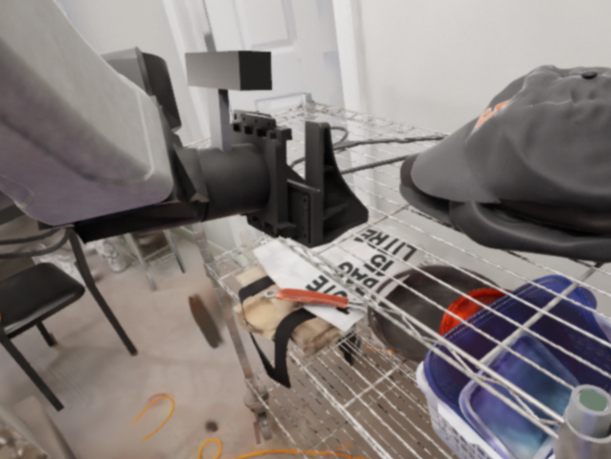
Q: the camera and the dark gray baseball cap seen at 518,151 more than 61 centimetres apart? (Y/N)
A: N.
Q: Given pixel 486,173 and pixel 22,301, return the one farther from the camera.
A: It would be pixel 22,301.
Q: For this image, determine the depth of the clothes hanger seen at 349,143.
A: 80.8 centimetres or so.
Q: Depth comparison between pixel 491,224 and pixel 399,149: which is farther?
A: That would be pixel 399,149.
